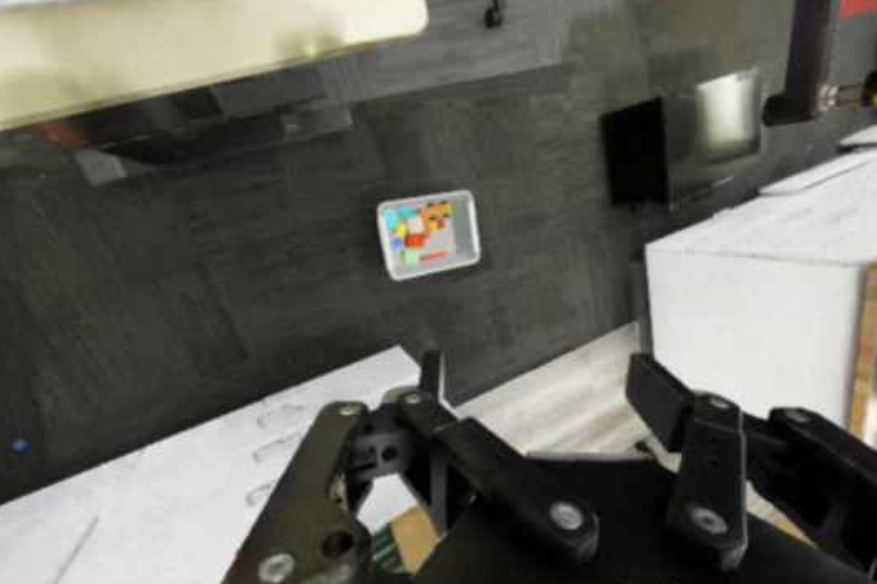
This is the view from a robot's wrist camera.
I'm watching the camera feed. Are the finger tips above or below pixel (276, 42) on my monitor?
The finger tips appear below pixel (276, 42) in the shot.
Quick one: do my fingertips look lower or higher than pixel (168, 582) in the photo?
The fingertips are higher in the photo.
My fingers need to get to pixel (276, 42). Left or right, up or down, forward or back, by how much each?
Head 21.8cm left, 21.7cm up and 29.3cm forward.
